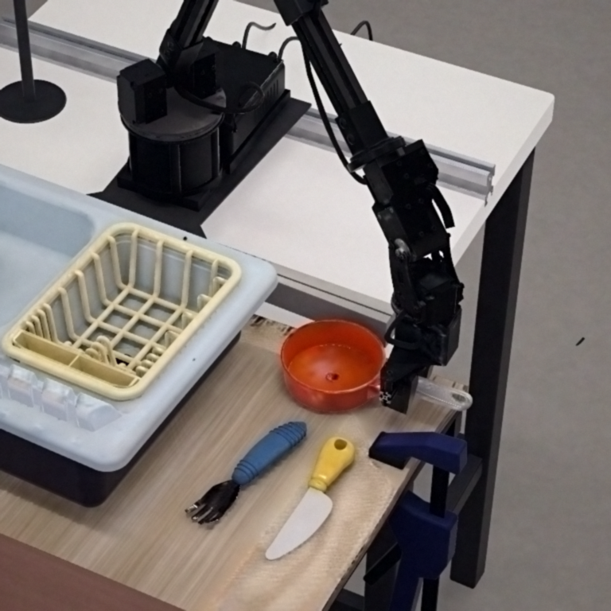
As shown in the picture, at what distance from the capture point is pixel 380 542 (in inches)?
77.85

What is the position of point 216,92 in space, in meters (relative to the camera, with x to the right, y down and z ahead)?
(-0.082, -0.196, 1.721)

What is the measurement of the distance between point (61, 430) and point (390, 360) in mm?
272

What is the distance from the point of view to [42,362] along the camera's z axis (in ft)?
4.903

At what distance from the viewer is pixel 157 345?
5.203ft

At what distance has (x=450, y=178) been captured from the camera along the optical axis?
1.814 meters

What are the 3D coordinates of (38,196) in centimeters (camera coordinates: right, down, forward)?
(-23.8, -9.7, 166.5)

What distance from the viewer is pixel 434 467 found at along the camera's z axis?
5.022 ft

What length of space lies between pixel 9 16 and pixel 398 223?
0.694 meters

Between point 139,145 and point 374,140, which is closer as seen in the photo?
point 374,140

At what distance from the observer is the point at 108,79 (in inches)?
76.30

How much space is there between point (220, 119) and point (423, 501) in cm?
40.1

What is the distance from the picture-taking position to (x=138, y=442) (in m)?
1.446

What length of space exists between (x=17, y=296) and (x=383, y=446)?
1.188 ft

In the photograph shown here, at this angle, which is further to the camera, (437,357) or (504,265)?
(504,265)

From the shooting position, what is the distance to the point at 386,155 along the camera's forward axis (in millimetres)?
1449

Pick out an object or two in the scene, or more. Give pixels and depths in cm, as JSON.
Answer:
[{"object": "blue fork", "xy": [289, 435], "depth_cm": 154.3}, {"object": "yellow-handled knife", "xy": [304, 519], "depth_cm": 148.9}, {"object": "orange container", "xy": [322, 379], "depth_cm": 160.9}, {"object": "pale yellow dish rack", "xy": [36, 352], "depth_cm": 153.3}]
